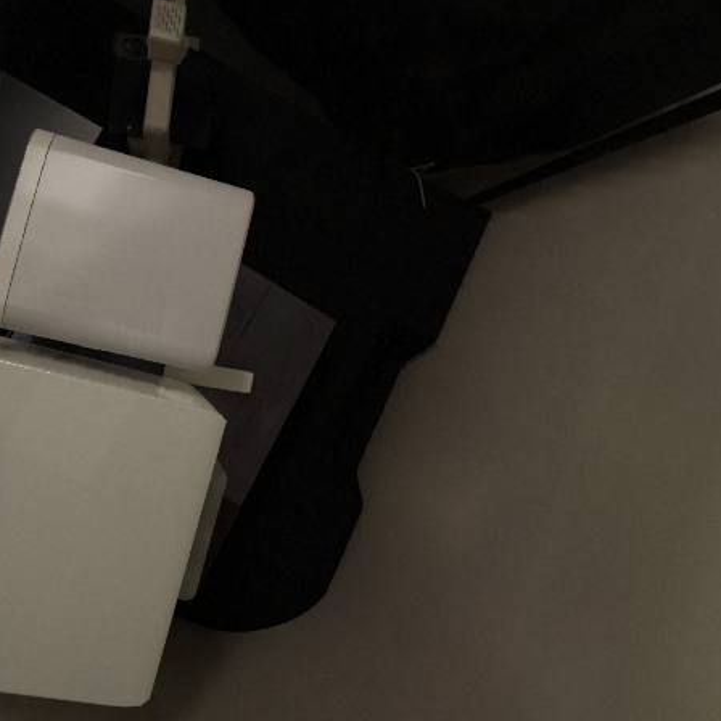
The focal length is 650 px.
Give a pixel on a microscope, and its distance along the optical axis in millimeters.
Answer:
(164,116), 948 millimeters

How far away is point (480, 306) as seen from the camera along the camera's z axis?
1417mm

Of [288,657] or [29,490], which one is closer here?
[29,490]

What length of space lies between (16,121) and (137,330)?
576 millimetres

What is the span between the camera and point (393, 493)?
1.400 meters

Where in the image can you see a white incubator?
(34, 504)

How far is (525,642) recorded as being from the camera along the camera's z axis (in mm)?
887

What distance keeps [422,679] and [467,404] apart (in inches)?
19.01

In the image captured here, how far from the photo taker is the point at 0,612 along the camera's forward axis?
684 mm

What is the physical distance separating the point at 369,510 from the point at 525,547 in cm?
55.1

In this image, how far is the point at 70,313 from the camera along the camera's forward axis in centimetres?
78.8

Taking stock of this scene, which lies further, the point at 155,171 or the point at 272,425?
the point at 272,425

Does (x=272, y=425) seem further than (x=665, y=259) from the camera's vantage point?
Yes

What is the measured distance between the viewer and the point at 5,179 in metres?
1.088

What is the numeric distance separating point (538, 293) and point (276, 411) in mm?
543

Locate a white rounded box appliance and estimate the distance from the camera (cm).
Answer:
(142, 232), 80.6 cm

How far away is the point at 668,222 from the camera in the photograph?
98.5cm

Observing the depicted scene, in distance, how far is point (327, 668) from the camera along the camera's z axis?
1.224 m

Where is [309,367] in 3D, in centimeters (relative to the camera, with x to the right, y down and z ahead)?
(-10.1, 1.2, 127.3)

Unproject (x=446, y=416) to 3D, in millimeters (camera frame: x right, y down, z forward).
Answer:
(172, 109, 1339)
